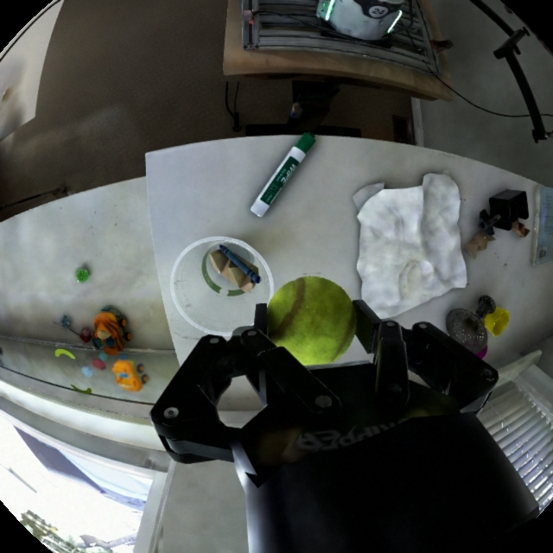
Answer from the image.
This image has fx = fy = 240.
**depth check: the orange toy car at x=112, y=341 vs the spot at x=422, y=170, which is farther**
The orange toy car at x=112, y=341

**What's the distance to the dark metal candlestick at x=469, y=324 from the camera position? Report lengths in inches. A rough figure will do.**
13 inches

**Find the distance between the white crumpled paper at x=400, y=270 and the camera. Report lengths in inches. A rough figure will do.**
13 inches

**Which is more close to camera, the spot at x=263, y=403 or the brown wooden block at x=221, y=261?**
The spot at x=263, y=403

